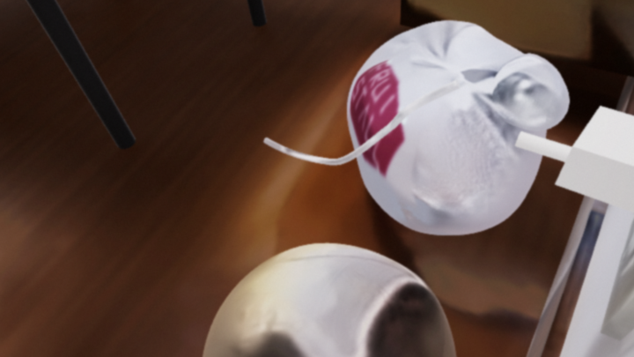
Prompt: Out of the point at (498,75) and the point at (71,45), which is closer in?
a) the point at (498,75)
b) the point at (71,45)
Response: a)

Prompt: Which is closer to where the photo was taken from, the point at (320,280) or the point at (426,110)?
a) the point at (426,110)
b) the point at (320,280)
Response: b)

Prompt: In this picture, how far from the camera is the point at (553,108)?
a) 0.374 meters
b) 0.184 meters
Response: a)

Prompt: distance camera the point at (434,117)
a) 0.393 meters
b) 0.782 meters
Response: a)

Prompt: Could you work out the distance between the point at (71,45) and the point at (498,75)?
a) 0.486 meters
b) 0.140 meters
c) 0.075 meters
d) 0.261 meters
Response: a)

